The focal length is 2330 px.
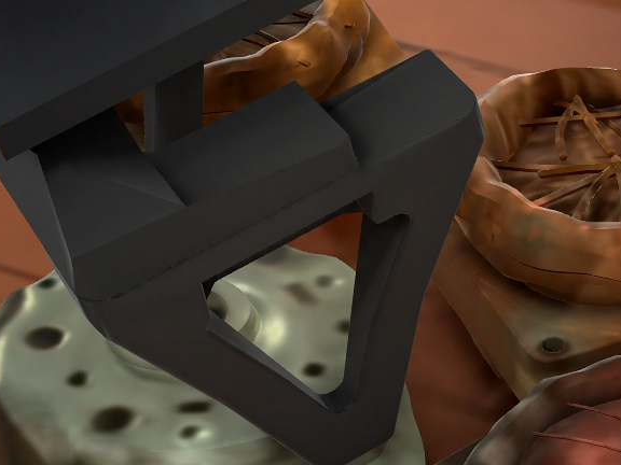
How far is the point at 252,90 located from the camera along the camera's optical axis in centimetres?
48.2

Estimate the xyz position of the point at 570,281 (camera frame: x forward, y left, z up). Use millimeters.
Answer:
(431, -48, -9)

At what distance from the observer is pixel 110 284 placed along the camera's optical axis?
0.34m

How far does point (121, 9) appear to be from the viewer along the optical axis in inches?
13.61

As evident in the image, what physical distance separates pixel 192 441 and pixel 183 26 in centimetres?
9.8

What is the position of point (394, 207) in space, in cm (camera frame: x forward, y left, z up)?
(35.7, -1.3, 0.4)

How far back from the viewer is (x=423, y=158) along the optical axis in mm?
351

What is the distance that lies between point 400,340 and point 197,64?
3.52 inches

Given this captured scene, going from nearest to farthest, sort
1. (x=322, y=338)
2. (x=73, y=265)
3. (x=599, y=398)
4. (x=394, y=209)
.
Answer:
(x=73, y=265)
(x=394, y=209)
(x=599, y=398)
(x=322, y=338)

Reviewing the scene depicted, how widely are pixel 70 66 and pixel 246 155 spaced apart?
1.17 inches

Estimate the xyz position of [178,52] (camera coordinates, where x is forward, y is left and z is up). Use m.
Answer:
(0.338, 0.019, 0.026)

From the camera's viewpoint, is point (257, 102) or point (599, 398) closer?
point (257, 102)

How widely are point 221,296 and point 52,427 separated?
0.04 metres

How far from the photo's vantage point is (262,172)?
1.128ft

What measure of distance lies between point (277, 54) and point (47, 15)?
0.14 m

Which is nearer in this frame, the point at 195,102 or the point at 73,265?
the point at 73,265

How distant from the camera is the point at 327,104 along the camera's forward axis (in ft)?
1.19

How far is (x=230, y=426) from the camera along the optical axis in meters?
0.41

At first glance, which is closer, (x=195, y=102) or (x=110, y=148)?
(x=110, y=148)

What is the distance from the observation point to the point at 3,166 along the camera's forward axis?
1.199ft

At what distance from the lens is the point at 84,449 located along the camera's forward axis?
412mm

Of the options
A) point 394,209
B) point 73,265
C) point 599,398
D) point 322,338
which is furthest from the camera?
point 322,338
